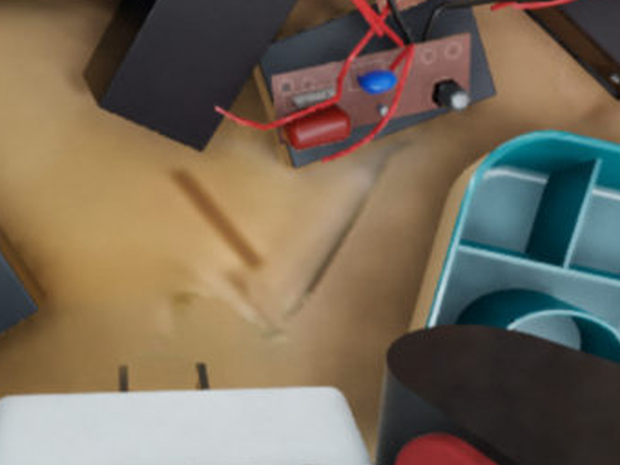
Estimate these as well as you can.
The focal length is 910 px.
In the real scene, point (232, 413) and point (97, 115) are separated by twelve centimetres, point to point.
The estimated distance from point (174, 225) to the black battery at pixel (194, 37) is five centimetres.
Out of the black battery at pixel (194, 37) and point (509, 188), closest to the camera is the black battery at pixel (194, 37).
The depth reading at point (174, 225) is twenty-three centimetres.
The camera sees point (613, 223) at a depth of twenty-four centimetres.
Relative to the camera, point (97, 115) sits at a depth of twenty-two centimetres.
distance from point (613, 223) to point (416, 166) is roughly five centimetres
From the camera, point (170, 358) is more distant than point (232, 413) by eleven centimetres.
